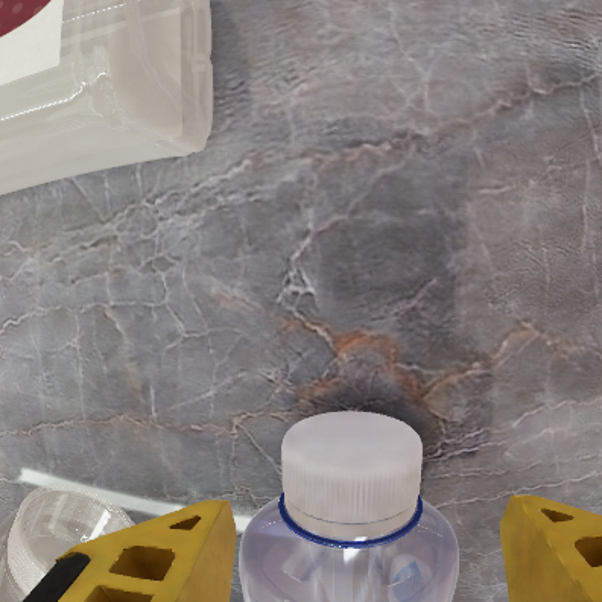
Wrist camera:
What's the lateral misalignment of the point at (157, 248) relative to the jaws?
Left 5.6 centimetres
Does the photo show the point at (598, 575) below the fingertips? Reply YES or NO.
YES
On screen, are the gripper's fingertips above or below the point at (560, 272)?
Below
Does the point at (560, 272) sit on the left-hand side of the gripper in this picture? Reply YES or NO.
NO
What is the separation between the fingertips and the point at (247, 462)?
4.4 centimetres
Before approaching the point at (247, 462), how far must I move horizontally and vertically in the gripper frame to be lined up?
Left 3.4 centimetres, down 1.3 centimetres
